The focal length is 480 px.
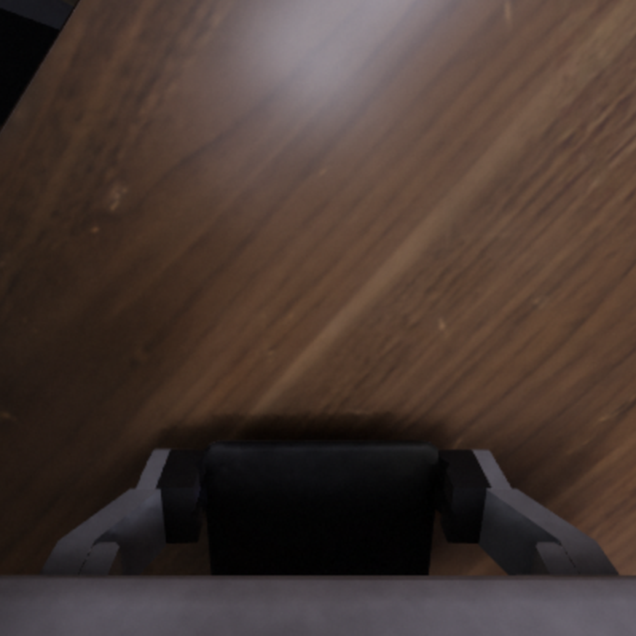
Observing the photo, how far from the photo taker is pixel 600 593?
91mm

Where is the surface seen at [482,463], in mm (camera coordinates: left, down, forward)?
(-44, 38, 135)

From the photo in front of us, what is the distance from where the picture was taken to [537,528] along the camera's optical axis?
11.5 cm

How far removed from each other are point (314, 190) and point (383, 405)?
0.075 meters

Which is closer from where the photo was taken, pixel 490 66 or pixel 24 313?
pixel 490 66

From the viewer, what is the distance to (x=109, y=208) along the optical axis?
13.5 cm

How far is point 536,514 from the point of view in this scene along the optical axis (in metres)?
0.118

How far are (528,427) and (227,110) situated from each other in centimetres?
14.1

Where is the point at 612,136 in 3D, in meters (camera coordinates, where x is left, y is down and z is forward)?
(-0.082, -0.051, 0.132)

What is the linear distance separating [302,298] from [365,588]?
0.080 m

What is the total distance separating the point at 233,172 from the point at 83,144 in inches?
1.67

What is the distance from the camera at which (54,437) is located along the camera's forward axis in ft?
0.542

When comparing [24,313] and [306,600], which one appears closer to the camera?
[306,600]

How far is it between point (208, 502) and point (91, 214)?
90 mm

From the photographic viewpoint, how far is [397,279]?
5.78 inches

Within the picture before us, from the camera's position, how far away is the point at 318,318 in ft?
0.496

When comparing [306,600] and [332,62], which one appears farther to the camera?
[332,62]

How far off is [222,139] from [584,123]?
101mm

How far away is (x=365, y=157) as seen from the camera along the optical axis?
0.432 ft

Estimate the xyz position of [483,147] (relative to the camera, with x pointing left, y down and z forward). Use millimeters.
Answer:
(-46, -49, 132)

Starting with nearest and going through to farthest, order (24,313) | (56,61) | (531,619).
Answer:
(531,619) → (56,61) → (24,313)

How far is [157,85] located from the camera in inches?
4.80

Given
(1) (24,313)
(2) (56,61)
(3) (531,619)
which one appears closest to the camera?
(3) (531,619)
